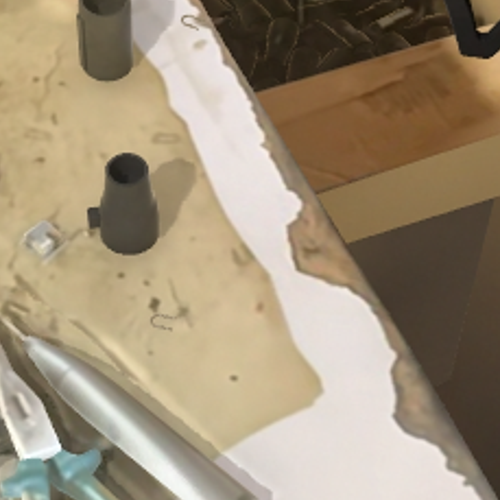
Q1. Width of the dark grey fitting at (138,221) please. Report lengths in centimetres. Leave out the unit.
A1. 2

